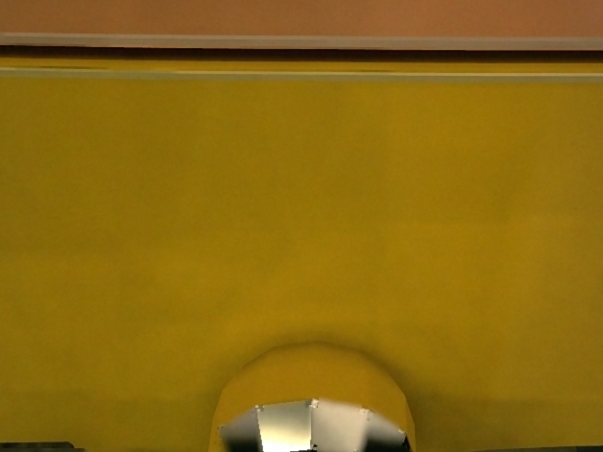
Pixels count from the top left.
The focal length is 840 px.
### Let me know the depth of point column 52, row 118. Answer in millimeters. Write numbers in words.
Sixty-nine millimetres

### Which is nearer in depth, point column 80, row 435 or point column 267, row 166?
Point column 267, row 166

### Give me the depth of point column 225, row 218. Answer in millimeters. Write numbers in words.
Seventy-five millimetres

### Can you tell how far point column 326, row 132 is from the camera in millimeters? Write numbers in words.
Sixty-eight millimetres

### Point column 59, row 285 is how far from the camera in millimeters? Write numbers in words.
Eighty-three millimetres

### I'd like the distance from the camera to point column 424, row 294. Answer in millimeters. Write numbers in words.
Eighty-one millimetres

